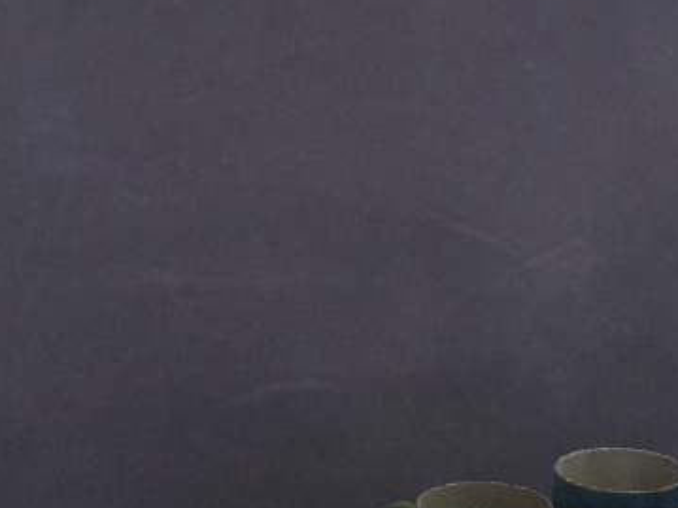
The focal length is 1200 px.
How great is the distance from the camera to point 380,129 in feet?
2.534

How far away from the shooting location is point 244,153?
0.743 metres

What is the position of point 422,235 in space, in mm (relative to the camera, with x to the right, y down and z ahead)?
(55, -12, 793)

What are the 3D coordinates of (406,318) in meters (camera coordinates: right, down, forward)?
(0.045, 0.043, 0.798)

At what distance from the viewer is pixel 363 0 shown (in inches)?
29.78

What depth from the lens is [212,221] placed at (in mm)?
741

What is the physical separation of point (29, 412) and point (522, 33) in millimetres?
394

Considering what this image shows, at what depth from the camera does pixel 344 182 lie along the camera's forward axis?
76.9 cm

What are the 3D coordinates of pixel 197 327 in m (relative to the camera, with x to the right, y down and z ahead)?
(-0.086, 0.046, 0.747)

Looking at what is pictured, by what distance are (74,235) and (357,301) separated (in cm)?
18.3

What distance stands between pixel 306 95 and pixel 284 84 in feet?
0.052

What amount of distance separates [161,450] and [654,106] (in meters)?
0.414

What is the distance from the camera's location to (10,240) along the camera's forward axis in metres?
0.701

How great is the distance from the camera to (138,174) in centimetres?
72.2

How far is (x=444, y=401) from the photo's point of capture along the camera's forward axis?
817mm

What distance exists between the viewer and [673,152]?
2.810 feet
